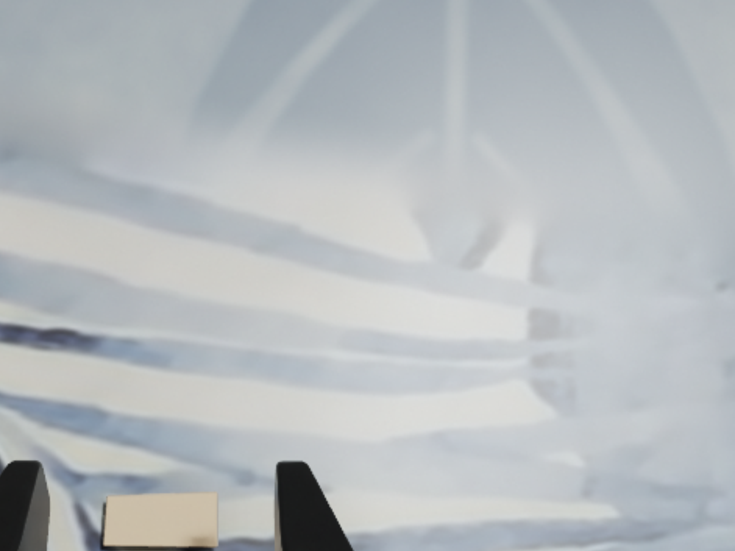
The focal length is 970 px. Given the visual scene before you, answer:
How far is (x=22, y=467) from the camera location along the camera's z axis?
0.12 meters

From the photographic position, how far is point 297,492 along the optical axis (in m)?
0.12

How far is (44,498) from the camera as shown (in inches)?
4.81

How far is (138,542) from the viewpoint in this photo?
16.5 centimetres

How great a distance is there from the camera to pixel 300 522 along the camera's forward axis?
115mm

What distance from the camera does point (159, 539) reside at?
0.17 metres

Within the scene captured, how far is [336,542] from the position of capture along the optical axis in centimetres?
11.3
